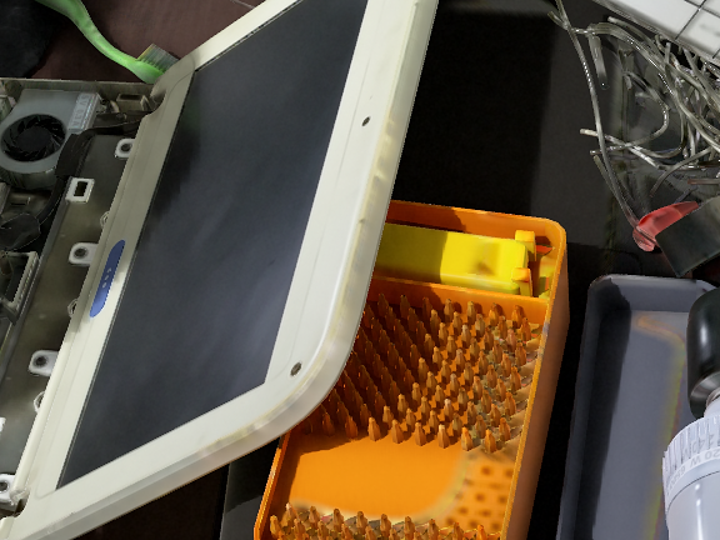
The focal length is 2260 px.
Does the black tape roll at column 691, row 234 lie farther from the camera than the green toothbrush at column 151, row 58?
nope
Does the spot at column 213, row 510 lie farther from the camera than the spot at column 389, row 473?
yep
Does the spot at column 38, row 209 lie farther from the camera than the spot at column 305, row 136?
yep
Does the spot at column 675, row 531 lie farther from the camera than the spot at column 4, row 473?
nope
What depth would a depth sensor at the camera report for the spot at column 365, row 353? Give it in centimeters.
81.1
